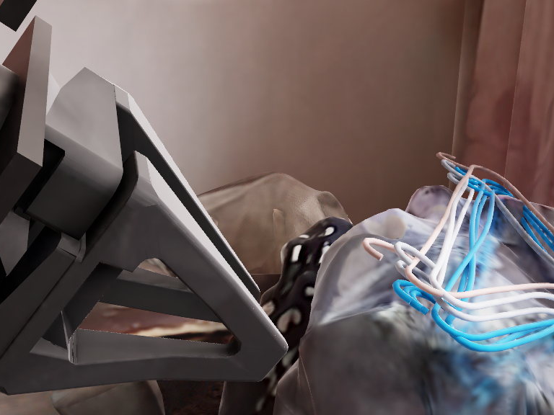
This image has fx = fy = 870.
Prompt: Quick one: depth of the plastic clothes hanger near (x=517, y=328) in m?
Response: approx. 0.559 meters

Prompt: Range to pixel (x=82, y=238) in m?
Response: approx. 0.204 meters

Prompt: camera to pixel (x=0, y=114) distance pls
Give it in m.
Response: approx. 0.203 meters

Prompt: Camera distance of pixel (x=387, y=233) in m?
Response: approx. 0.746 meters

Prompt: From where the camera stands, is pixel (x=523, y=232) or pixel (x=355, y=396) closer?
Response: pixel (x=355, y=396)

